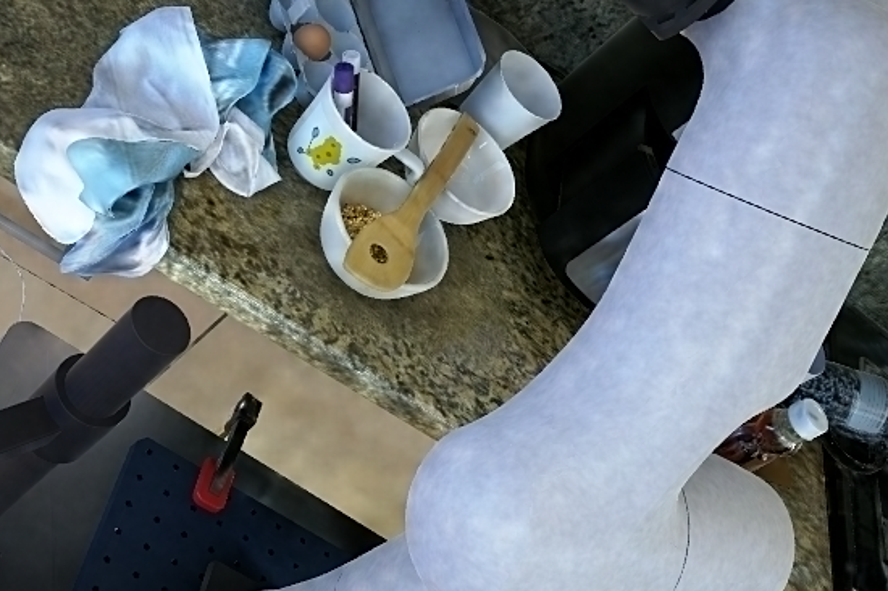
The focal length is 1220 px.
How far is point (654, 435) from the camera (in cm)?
59.6
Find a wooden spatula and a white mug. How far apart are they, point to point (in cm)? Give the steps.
Wooden spatula: at (397, 225), depth ≈ 111.1 cm
White mug: at (331, 142), depth ≈ 111.7 cm
Gap across the image ≈ 9.7 cm
Depth gap = 111.7 - 111.1 = 0.6 cm
Straight-line distance = sqrt(gap across the image^2 + depth gap^2) = sqrt(9.7^2 + 0.6^2) = 9.7 cm
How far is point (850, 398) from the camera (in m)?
1.461
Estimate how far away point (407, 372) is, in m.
1.140
